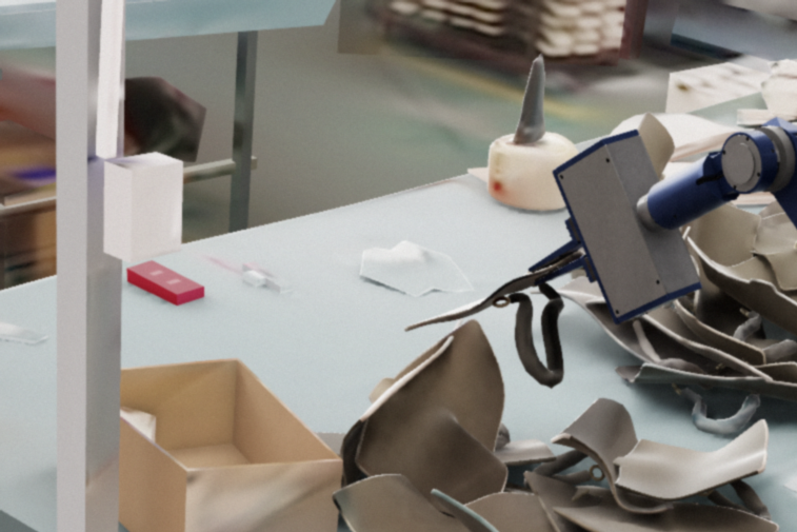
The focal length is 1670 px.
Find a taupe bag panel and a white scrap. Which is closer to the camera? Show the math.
Taupe bag panel: pixel (524, 347), depth ≈ 169.0 cm
White scrap: pixel (410, 270), depth ≈ 233.8 cm
Depths: 169.0 < 233.8
Answer: taupe bag panel
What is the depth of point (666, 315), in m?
2.240
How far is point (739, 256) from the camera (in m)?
2.383
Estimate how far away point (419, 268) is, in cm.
234.7
